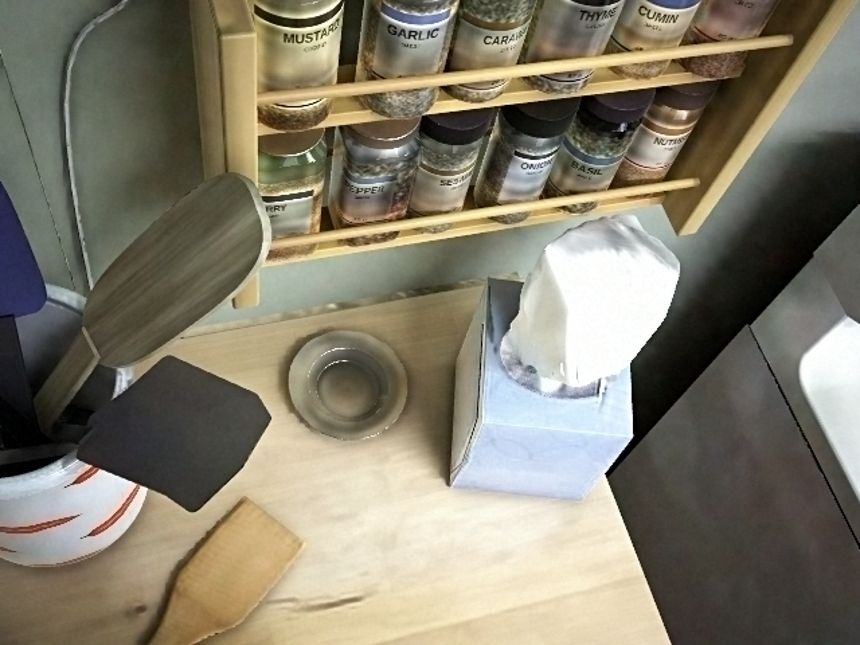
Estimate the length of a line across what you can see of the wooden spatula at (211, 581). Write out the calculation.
Actual size ≈ 6.0 cm
Edge pixels: (186, 560), (248, 613)
Size in pixels = √((248 - 186)² + (613 - 560)²) = 82 px
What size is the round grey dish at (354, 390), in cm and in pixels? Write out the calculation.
Actual size ≈ 9.6 cm
Edge pixels: (289, 385), (407, 385)
Size in pixels = 407 - 289 = 118 px
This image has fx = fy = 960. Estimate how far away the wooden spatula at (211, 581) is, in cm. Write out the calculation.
Distance = focal length · actual size / size in pixels = 960 · 6.0 / 82 = 70.2 cm
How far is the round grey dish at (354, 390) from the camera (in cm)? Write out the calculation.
Distance = focal length · actual size / size in pixels = 960 · 9.6 / 118 = 78.1 cm
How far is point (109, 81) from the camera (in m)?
0.537
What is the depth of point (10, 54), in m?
0.501
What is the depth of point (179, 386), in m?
0.556
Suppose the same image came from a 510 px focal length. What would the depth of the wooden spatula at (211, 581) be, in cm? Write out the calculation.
Distance = focal length · actual size / size in pixels = 510 · 6.0 / 82 = 37.3 cm
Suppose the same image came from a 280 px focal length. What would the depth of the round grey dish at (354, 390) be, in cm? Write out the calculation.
Distance = focal length · actual size / size in pixels = 280 · 9.6 / 118 = 22.8 cm
